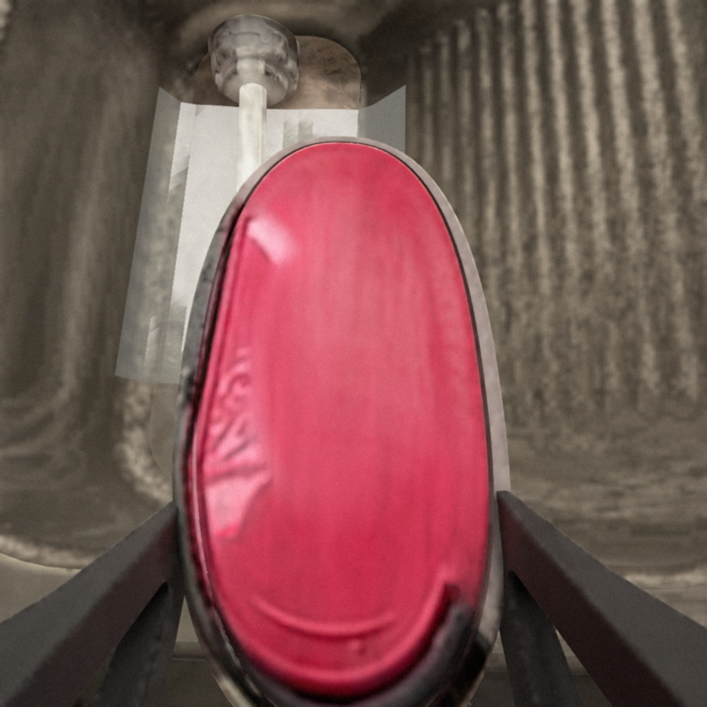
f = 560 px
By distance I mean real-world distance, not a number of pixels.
The distance from the spot at pixel (x=425, y=322) to the spot at pixel (x=250, y=662) is 0.070 m.
Between the spot at pixel (x=425, y=322) and the spot at pixel (x=250, y=662), the one more in the foreground is the spot at pixel (x=250, y=662).
Depth-wise, of the spot at pixel (x=534, y=699) and the spot at pixel (x=439, y=224), the nearer is the spot at pixel (x=534, y=699).
